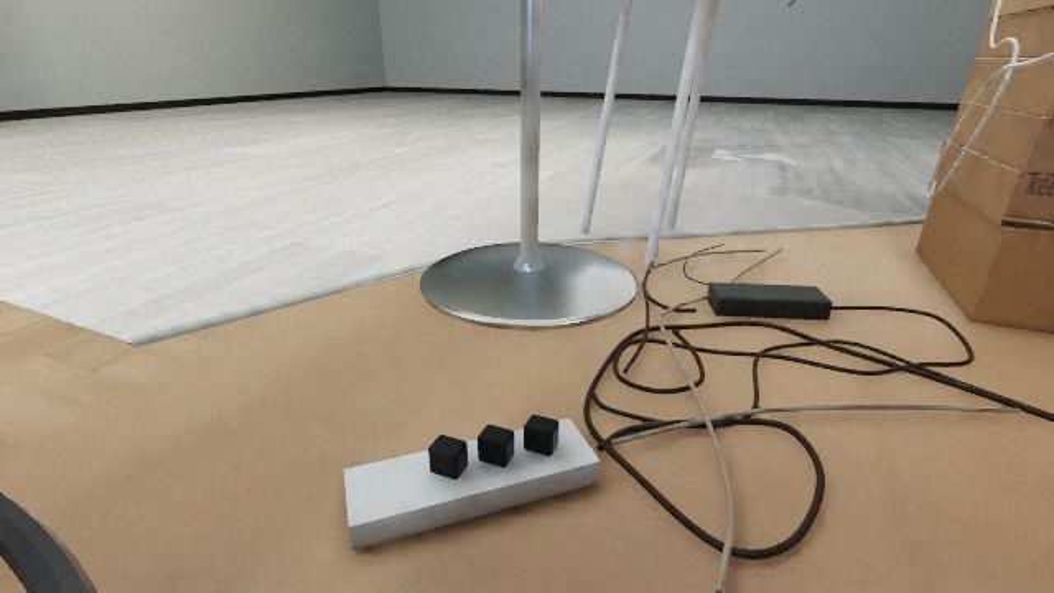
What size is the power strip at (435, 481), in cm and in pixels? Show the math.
Physical size ≈ 22.8 cm
Edge pixels: (347, 506), (586, 440)
Size in pixels = √((586 − 347)² + (506 − 440)²) = 248 px
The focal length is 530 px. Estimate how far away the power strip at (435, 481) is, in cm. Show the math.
Distance from the camera = focal length × physical size ÷ size in pixels = 530 × 22.8 ÷ 248 = 48.7 cm
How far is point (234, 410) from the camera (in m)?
0.625
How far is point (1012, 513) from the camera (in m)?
0.492
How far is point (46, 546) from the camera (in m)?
0.233
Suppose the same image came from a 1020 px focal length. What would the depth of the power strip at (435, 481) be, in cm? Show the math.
Distance from the camera = focal length × physical size ÷ size in pixels = 1020 × 22.8 ÷ 248 = 93.8 cm
